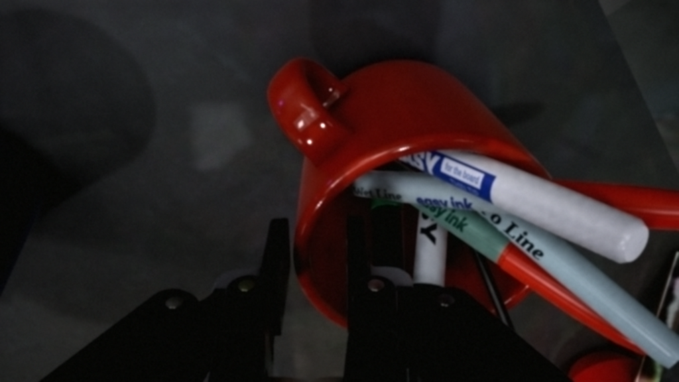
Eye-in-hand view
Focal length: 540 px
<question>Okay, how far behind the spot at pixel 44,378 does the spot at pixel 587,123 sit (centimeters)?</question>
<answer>Depth difference is 13.5 cm.</answer>
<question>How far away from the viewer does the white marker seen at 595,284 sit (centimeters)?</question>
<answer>Around 16.6 cm.</answer>
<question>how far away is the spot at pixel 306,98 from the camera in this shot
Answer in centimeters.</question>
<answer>Roughly 17.3 cm.</answer>
